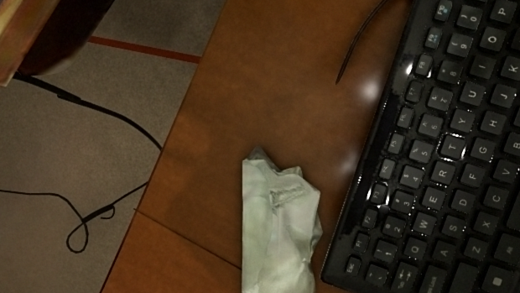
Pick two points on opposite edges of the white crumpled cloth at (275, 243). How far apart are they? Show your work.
Physical size ≈ 6.3 cm
Edge pixels: (242, 243), (316, 244)
Apparent size = √((316 − 242)² + (244 − 243)²) = 74 px
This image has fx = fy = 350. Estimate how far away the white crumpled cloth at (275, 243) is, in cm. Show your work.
Distance = focal length × physical size / apparent size = 350 × 6.3 / 74 = 29.8 cm
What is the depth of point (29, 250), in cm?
131.3
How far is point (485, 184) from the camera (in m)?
0.242
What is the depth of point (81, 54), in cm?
122.4
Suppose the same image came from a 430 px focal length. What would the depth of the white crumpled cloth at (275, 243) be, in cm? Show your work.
Distance = focal length × physical size / apparent size = 430 × 6.3 / 74 = 36.6 cm
